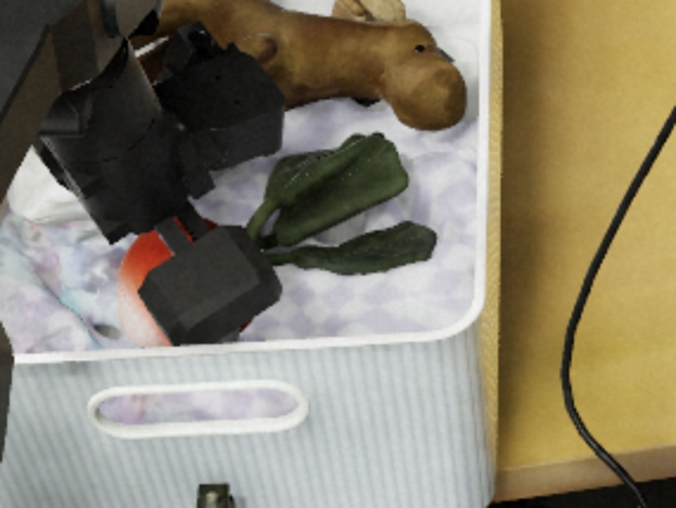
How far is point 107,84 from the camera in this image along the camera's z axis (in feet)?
5.025

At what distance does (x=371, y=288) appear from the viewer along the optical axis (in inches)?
67.28

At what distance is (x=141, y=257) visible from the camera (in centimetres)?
169.5

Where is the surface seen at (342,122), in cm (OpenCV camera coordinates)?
(0.3, -7.4, 180.7)

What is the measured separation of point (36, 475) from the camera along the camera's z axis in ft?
5.339

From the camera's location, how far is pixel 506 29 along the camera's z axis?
188.0 centimetres

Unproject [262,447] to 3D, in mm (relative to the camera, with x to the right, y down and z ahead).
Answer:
(-38, 96, 1601)

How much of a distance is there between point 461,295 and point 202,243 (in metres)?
0.167

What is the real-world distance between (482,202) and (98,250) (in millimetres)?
266

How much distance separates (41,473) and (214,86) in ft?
0.697

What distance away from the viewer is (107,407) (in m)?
1.683

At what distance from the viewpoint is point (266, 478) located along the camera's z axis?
162.2 centimetres

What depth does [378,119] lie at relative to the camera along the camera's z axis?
1820mm
